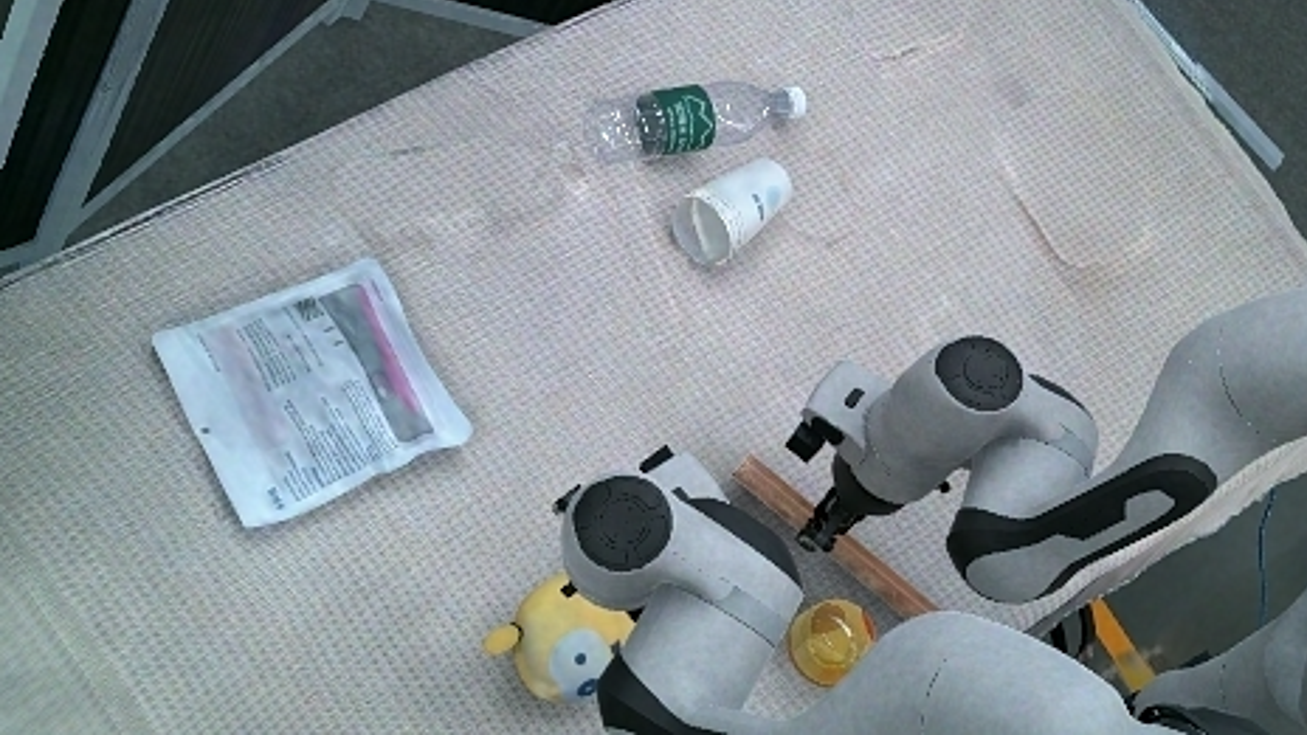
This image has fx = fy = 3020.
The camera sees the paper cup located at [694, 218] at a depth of 9.2 feet.
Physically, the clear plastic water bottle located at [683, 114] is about 0.7 feet in length.
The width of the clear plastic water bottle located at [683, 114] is 0.2 feet.
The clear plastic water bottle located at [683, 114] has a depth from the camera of 9.2 feet.
